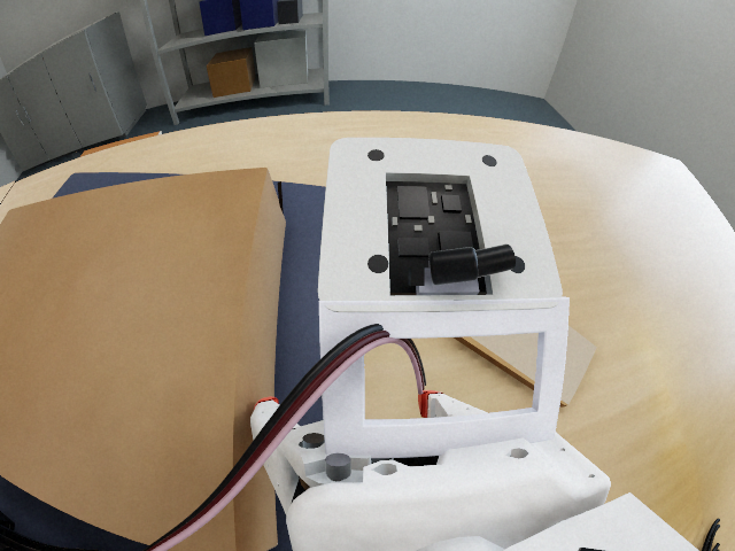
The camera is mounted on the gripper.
Tell me the gap between the fingertips and point (603,239).
(1) 9.9in
(2) 5.1in
1
Tell me the gap between the fingertips and point (682,364).
(1) 10.3in
(2) 34.5in
(3) 18.8in
1
Tell me the gap between the fingertips and point (308,294).
(1) 3.3in
(2) 5.6in
1
